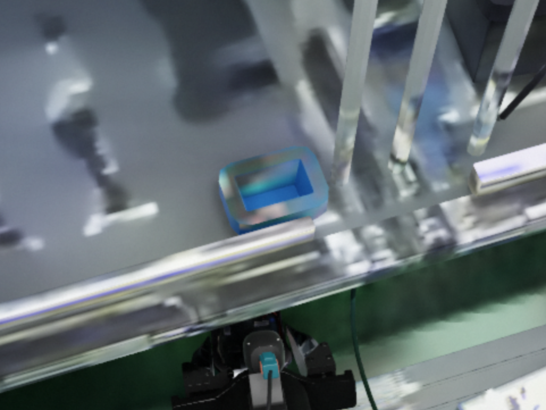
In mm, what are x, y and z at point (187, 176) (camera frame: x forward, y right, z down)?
(806, -63, -21)

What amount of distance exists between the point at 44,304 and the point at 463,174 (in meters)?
0.318

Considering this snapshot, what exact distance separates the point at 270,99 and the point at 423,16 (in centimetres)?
20.9

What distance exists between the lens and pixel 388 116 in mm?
836

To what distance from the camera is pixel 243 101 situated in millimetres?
840

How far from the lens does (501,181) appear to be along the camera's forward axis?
78.2 cm

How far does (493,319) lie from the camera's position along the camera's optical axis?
100.0cm

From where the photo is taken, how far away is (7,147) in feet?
2.674

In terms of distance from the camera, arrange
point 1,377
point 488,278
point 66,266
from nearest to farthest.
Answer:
1. point 1,377
2. point 66,266
3. point 488,278

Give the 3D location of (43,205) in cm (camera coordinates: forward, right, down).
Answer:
(79.2, -16.6, 0.0)

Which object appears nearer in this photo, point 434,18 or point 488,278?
point 434,18

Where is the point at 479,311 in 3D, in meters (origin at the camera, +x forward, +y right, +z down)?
(1.004, 0.188, 0.097)

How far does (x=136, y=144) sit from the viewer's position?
819 mm

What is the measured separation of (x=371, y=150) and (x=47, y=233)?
0.246m

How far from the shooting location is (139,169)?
80.8 cm

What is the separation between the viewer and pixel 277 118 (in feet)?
2.733

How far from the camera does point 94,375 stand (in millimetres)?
965

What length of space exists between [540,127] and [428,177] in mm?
99

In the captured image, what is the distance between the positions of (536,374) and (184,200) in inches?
11.37

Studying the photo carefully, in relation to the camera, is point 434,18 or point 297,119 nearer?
point 434,18

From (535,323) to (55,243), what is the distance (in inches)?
18.06

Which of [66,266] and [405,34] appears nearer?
[66,266]

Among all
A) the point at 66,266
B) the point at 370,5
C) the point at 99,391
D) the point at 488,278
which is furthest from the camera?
the point at 488,278
